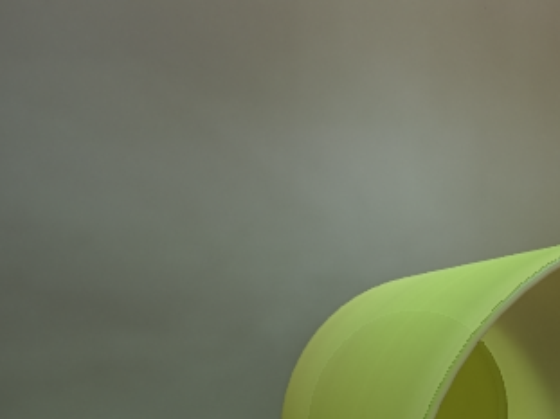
<question>Compute the norm of the vector from the spot at pixel <126, 112> to the spot at pixel <497, 168>. [cm] Reply in plain English.</question>
<answer>I'd say 7.6 cm.</answer>
<question>What's the camera depth reading for the spot at pixel <497, 168>, in cm? Reply in plain English.</question>
<answer>About 22.5 cm.</answer>
<question>Checking: how far is the spot at pixel <550, 35> from my camera right now, in cm? Reply in plain English.</question>
<answer>Estimated at 22.9 cm.</answer>
<question>Determine the distance from the spot at pixel <550, 35> to the spot at pixel <249, 105>. [cm] Reply in plain English.</question>
<answer>6.8 cm or so.</answer>
<question>Along the viewing direction, how far away is the spot at pixel <249, 105>, in cm? Reply in plain English.</question>
<answer>Maybe 20.9 cm.</answer>
<question>From the camera, how far is the spot at pixel <2, 220>, in cm? Reply in plain English.</question>
<answer>The depth is 19.7 cm.</answer>
